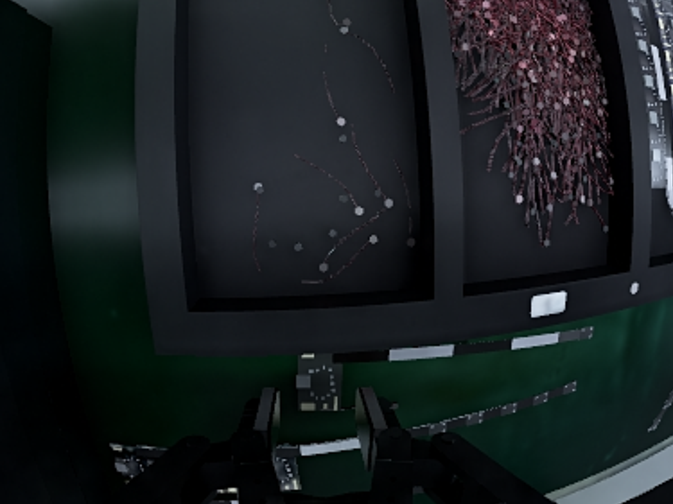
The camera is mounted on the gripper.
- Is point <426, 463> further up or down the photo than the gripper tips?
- Down
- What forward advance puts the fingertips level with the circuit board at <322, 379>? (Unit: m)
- ~0.025 metres
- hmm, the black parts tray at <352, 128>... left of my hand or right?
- Right
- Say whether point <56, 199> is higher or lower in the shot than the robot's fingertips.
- Higher
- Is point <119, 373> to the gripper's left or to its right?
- Left
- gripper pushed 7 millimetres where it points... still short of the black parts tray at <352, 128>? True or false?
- True
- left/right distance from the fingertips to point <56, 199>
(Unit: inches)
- Left 5.5 inches
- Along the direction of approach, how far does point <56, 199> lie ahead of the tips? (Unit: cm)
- ~2.7 centimetres
